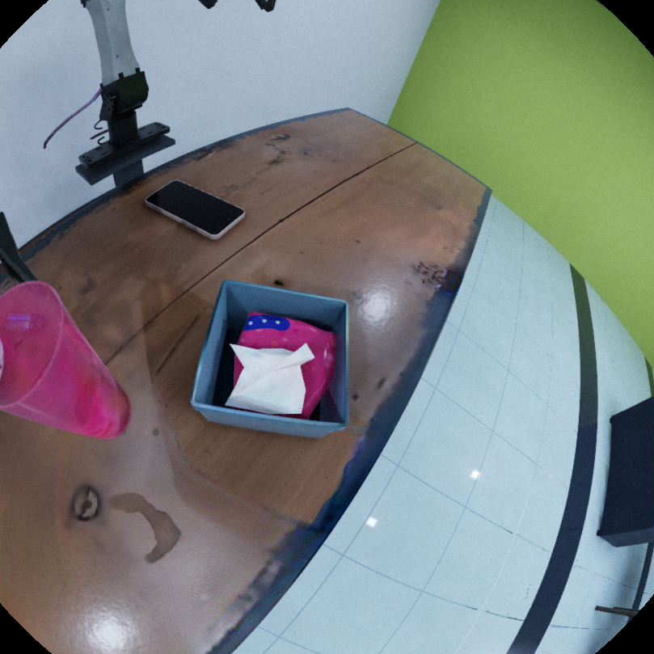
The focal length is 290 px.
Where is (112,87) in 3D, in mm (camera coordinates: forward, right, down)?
(283, -364, -409)

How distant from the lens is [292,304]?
27.6 centimetres

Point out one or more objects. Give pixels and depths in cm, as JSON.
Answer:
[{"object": "smartphone", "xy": [194, 212], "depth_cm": 38.4}, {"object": "pink plastic cup", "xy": [75, 388], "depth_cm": 13.4}, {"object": "white tissue", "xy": [276, 386], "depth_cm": 22.6}]

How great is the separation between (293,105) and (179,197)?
1516 mm

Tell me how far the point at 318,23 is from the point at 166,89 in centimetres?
94.9

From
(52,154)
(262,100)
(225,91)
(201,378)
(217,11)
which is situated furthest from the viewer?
(262,100)

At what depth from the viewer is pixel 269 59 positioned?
0.986m

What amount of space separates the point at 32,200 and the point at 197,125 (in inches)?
30.02

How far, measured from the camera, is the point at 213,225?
379 mm

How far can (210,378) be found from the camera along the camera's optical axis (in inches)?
9.72

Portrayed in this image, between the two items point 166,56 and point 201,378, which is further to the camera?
point 166,56

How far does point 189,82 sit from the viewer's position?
2.565 ft

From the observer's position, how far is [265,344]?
25.3cm

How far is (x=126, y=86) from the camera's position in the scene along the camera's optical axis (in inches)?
11.66

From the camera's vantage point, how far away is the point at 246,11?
66.4cm

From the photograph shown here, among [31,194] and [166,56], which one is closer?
[31,194]

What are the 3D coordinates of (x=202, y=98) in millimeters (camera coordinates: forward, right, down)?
(898, -524, -969)

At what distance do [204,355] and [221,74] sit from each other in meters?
1.328
